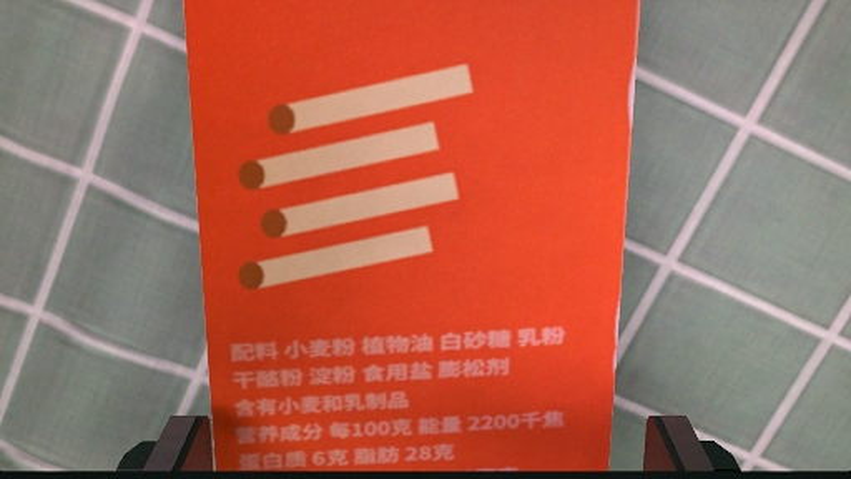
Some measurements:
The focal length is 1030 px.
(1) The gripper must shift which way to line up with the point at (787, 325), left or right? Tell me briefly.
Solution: Easy: right.
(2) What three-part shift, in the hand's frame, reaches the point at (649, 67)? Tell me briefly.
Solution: 5.1 cm right, 6.8 cm up and 5.3 cm forward to get there.
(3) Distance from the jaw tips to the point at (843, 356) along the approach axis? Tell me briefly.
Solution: 5.4 cm along the approach axis.
